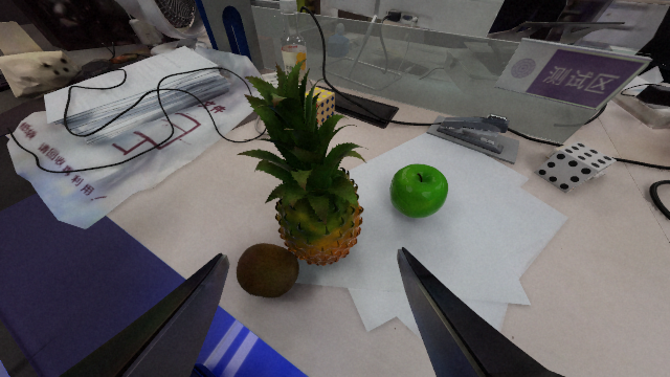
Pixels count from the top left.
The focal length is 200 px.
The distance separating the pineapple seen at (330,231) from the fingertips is 8 cm.
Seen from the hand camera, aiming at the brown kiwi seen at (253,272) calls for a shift down.
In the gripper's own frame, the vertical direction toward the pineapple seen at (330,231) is down.
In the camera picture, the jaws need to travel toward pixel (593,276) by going down.
